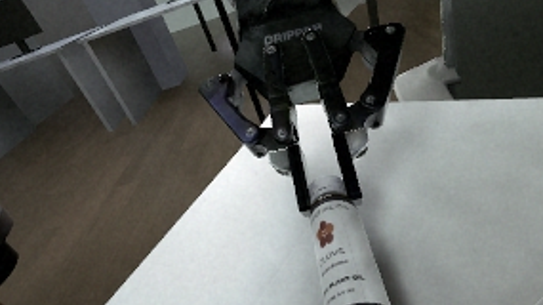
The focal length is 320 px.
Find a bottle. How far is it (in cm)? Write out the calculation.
Position in the image: (340, 233)
Edge pixels: (318, 271), (373, 258)
Apparent size = √((373 − 318)² + (271 − 258)²) = 57 px
Physical size ≈ 2.3 cm
Depth = focal length × physical size ÷ apparent size = 320 × 2.3 ÷ 57 = 12.9 cm
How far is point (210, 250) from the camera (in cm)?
19.4
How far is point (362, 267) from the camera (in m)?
0.121
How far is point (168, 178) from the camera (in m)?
1.737
